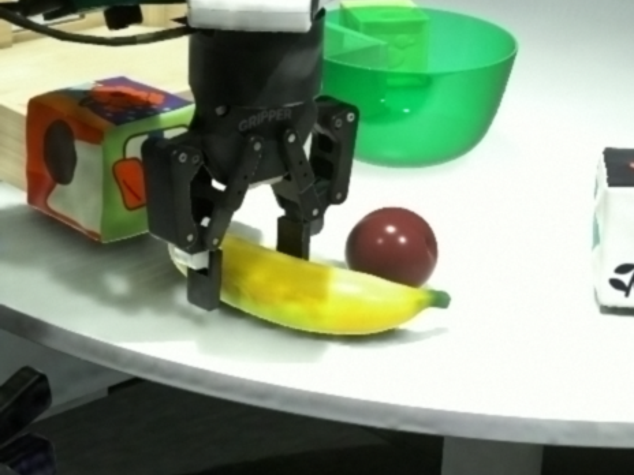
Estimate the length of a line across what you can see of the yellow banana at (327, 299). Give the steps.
True size ~ 3.7 cm
Edges: (319, 332), (337, 267)
Size in the image = sqrt((337 - 319)**2 + (332 - 267)**2) = 67 px
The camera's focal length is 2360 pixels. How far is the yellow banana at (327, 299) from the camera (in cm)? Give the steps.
Depth = focal length * true size / size in the image = 2360 * 3.7 / 67 = 130.3 cm
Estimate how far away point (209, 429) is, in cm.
282.9
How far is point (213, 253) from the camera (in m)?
1.305
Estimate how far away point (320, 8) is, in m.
1.249
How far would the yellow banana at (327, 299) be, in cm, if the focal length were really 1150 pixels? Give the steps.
Depth = focal length * true size / size in the image = 1150 * 3.7 / 67 = 63.5 cm
